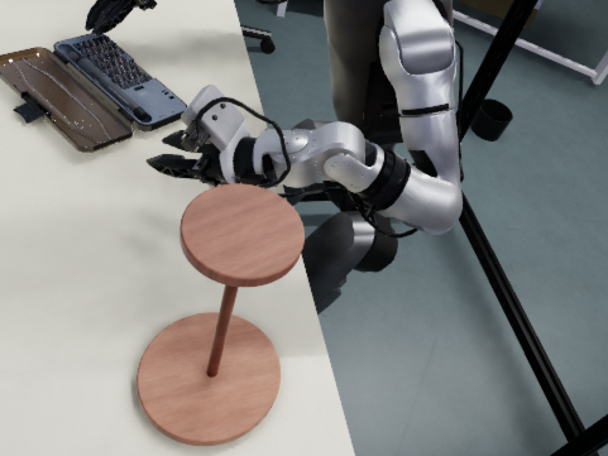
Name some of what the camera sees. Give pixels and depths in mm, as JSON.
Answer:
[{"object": "dark grey electric screwdriver", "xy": [124, 99], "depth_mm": 857}, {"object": "screwdriver bit case", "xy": [37, 78], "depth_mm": 870}]

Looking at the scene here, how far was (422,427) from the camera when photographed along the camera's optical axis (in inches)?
59.00

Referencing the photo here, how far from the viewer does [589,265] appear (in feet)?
6.55

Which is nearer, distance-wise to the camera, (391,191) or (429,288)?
(391,191)

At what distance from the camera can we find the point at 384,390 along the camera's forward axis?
1.54 metres

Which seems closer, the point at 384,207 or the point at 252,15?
the point at 384,207

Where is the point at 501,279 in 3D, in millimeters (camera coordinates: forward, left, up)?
(1703, -595, -157)

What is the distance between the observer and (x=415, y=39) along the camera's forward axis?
631mm

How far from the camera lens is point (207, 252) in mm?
440

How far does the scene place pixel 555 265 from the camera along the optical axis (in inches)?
77.23

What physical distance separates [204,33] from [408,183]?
55.7 centimetres

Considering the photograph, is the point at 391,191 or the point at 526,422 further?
the point at 526,422

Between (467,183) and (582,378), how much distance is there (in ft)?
2.63

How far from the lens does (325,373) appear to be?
2.224 feet

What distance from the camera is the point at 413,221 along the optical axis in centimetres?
67.1

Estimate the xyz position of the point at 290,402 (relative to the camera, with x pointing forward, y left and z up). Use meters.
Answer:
(0.649, 0.011, -0.186)

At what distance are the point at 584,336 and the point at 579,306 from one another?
118 mm

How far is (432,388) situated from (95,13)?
1.20 m
